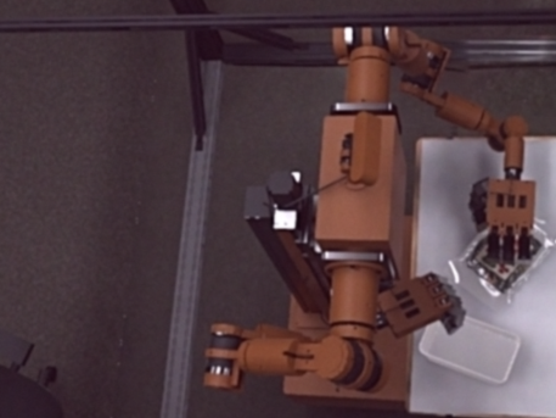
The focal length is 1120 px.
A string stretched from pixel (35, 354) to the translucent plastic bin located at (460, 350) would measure 1.64 metres.
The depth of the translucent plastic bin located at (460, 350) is 3.01 metres.
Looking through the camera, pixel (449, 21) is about 1.87 metres away.
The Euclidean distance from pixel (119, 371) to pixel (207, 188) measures 0.72 metres.
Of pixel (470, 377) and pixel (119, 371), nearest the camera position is pixel (470, 377).
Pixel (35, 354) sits 3.95 metres from the camera.
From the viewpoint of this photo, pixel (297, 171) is 4.00 metres away.
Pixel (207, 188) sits 4.03 metres from the camera.
